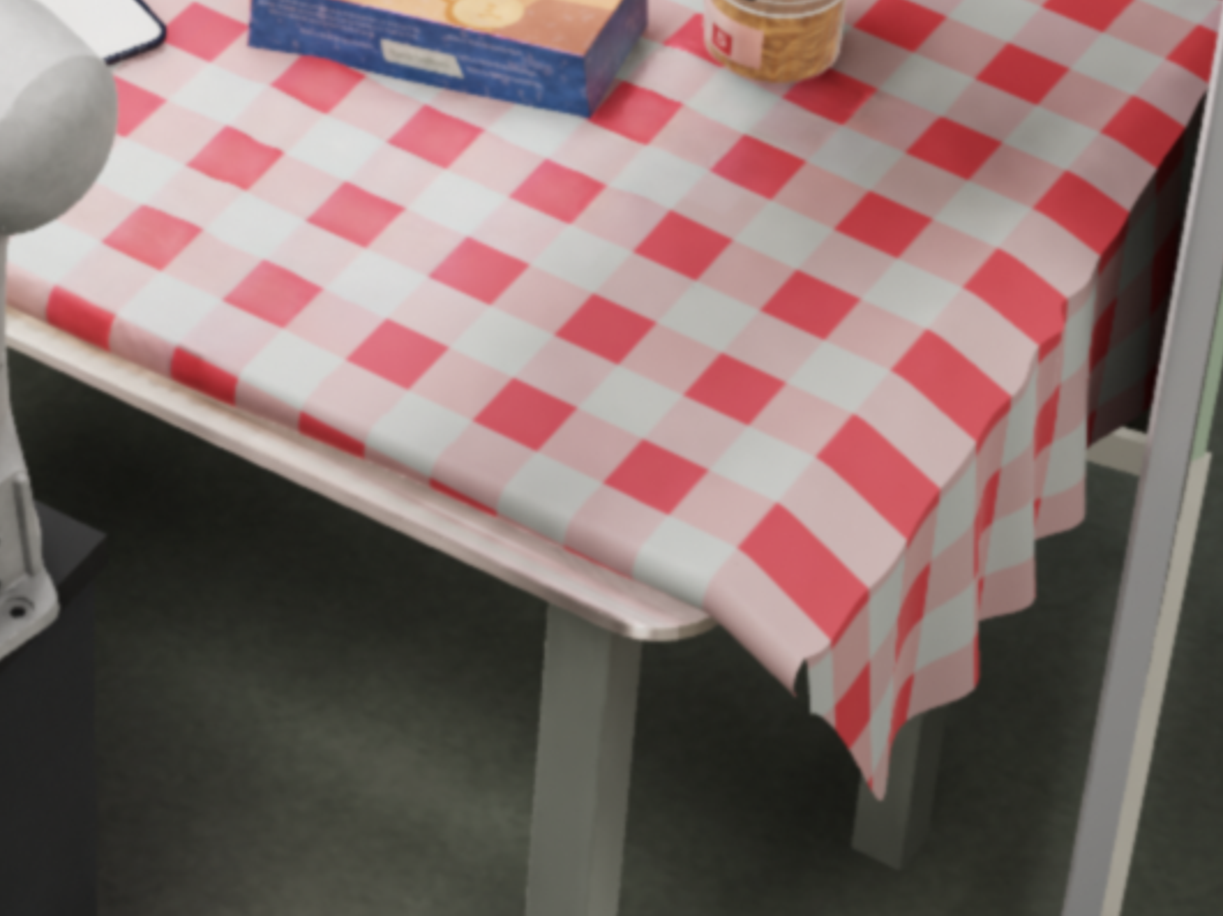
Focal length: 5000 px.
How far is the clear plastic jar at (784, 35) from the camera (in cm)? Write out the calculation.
Actual size ≈ 7.9 cm
Edge pixels: (703, 26), (839, 42)
Size in the image = √((839 − 703)² + (42 − 26)²) = 137 px
Depth = focal length × actual size / size in the image = 5000 × 7.9 / 137 = 288.3 cm
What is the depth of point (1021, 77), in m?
2.920
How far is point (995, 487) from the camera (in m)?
2.788
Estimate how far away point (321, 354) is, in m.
2.710
